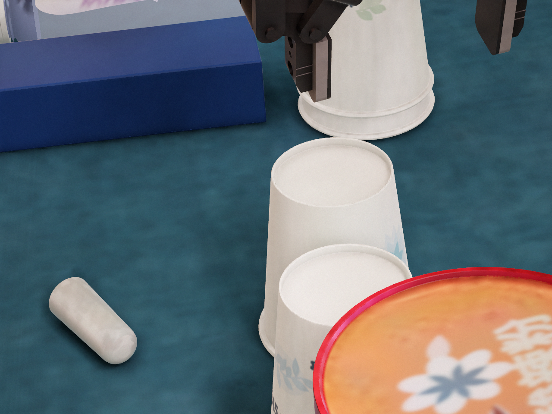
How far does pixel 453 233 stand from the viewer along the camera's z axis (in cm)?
84.5

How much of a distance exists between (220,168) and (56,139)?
0.308 ft

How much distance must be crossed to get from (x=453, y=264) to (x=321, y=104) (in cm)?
13.7

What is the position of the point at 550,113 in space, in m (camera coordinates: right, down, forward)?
(0.148, -0.051, 0.927)

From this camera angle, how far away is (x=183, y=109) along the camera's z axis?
36.46 inches

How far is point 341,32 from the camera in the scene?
2.914 ft

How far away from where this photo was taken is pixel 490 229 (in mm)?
846

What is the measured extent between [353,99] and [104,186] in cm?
13.8

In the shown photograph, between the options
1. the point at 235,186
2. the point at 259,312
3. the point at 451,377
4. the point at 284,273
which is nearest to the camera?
the point at 451,377

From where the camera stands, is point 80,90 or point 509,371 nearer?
point 509,371

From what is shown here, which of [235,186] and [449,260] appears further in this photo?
[235,186]

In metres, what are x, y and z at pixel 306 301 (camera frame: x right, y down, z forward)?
(0.012, 0.037, 0.678)

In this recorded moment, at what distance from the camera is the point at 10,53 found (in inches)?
36.91

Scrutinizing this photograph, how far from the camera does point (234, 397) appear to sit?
29.82 inches

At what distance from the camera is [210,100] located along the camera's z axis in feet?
3.03

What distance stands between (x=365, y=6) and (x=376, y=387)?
34.1 centimetres

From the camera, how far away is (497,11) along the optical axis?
0.71 m
